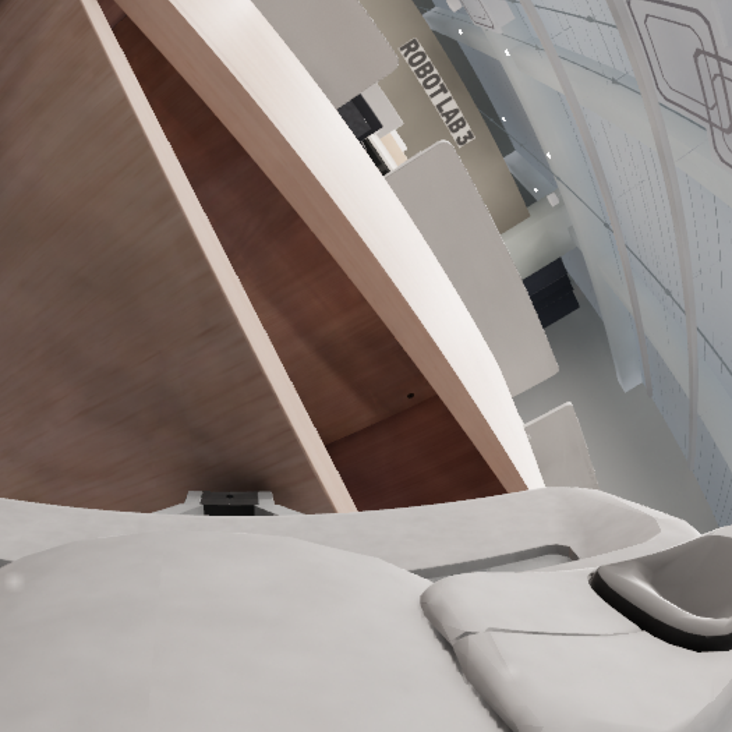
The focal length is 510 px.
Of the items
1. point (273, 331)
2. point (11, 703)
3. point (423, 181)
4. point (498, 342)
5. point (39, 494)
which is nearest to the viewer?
point (11, 703)

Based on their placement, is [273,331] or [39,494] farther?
[273,331]

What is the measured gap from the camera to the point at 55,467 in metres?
0.199

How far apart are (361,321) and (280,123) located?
62.3cm

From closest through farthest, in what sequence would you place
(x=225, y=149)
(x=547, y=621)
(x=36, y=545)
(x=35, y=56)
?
(x=547, y=621), (x=36, y=545), (x=35, y=56), (x=225, y=149)

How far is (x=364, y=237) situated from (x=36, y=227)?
0.625 ft

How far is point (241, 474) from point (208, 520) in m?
0.060

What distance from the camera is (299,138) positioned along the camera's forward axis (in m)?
0.278

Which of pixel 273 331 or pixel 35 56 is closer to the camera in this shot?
pixel 35 56

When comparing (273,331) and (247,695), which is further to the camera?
(273,331)

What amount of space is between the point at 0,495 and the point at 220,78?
254 mm

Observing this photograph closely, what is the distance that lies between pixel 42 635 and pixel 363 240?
286mm

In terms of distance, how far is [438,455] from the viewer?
945 mm

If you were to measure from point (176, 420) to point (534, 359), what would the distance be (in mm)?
1978

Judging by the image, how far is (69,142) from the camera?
0.166 m

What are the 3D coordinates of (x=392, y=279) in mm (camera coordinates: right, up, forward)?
(17, 55, 321)

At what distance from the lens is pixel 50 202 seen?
0.173m

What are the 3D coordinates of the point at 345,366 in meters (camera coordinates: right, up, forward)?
(-0.039, 0.000, 0.944)

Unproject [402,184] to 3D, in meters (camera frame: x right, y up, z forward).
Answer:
(0.118, 0.516, 1.402)

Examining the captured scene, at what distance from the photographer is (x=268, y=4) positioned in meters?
0.991

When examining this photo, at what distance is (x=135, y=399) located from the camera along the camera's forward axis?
18.0cm

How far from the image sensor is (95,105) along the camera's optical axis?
0.160m

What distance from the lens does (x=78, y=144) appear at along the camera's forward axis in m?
0.165
